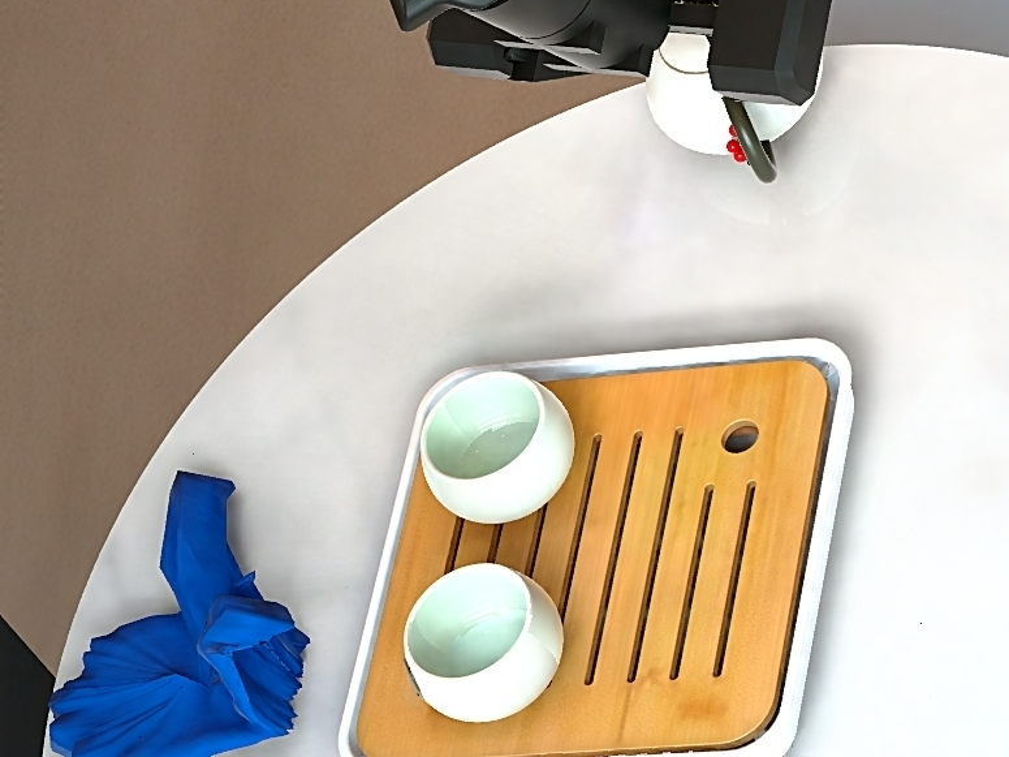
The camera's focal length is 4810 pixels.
The blue cloth appears at a camera distance of 2.04 metres.
The tea cup seen at x=481, y=424 has a width of 0.07 metres.
The range from the camera to the tea cup seen at x=481, y=424 is 2.08 metres.
